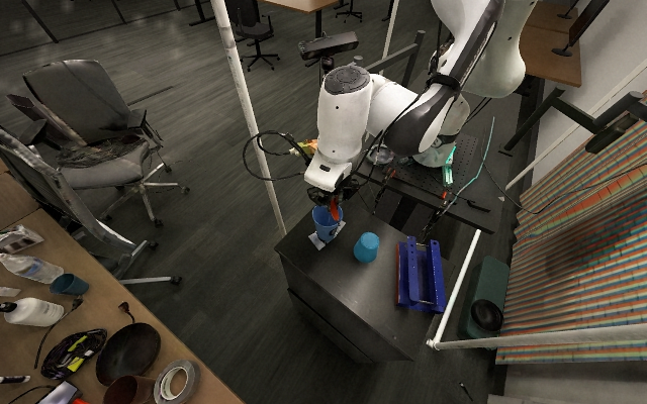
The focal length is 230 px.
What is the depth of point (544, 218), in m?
1.514
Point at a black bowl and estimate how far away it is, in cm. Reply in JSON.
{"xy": [131, 349], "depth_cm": 76.1}
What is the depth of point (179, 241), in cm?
178.0
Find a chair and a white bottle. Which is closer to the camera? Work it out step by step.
Chair: pixel (27, 176), depth ~ 97.8 cm
White bottle: pixel (24, 315), depth ~ 71.2 cm
Comparison: 71.2 < 97.8
Answer: white bottle
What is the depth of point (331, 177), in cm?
41.7
